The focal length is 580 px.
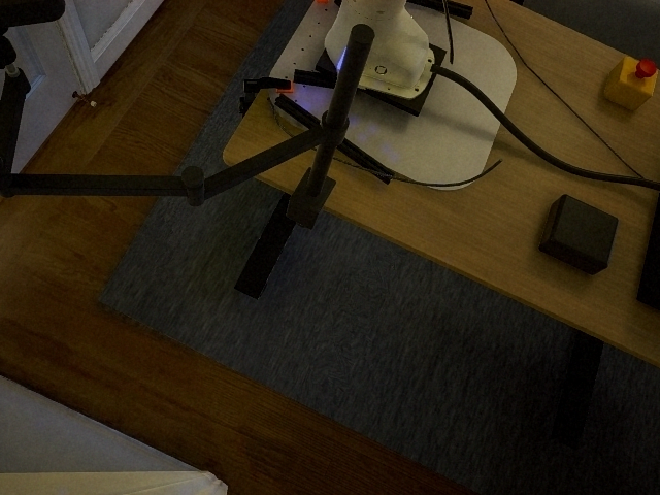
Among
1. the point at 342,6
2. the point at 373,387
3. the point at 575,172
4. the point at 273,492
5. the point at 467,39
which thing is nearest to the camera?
the point at 342,6

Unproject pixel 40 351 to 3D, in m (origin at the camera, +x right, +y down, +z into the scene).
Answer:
(-0.823, 0.295, 1.643)

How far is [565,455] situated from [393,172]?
1201 millimetres

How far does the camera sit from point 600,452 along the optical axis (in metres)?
1.792

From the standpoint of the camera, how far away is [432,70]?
1.129 metres

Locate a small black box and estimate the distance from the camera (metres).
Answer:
(568, 239), 1.063 metres

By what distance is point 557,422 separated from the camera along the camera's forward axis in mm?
1732

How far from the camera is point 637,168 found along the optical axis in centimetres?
121.4

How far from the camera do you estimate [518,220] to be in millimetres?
1122

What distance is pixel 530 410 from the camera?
1.804 metres

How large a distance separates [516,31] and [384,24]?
0.437 m

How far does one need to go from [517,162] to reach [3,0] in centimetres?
91.7

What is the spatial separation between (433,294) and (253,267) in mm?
598

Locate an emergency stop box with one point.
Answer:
(625,86)

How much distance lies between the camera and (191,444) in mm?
1618

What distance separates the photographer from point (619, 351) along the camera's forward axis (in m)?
1.926

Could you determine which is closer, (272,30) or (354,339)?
(354,339)

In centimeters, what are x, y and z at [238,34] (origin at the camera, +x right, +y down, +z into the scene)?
(-33.9, -79.2, 214.7)

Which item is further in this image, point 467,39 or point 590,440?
point 590,440
